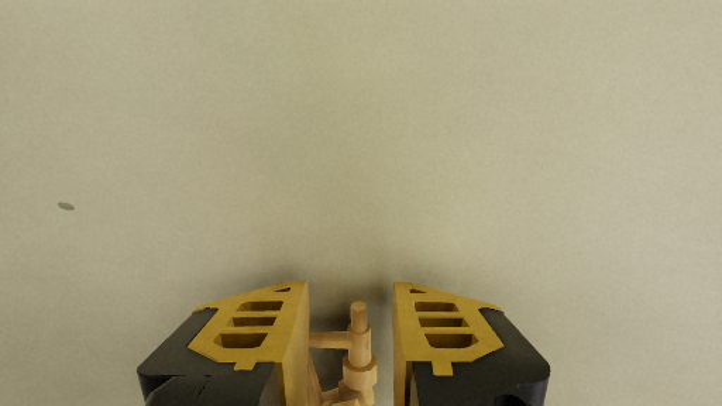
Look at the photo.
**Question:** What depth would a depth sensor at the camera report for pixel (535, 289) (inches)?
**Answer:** 6.8

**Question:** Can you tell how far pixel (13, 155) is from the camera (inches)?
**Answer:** 6.1

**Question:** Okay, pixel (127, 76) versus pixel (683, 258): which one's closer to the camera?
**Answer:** pixel (127, 76)

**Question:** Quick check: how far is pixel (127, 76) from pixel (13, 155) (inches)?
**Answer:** 1.6

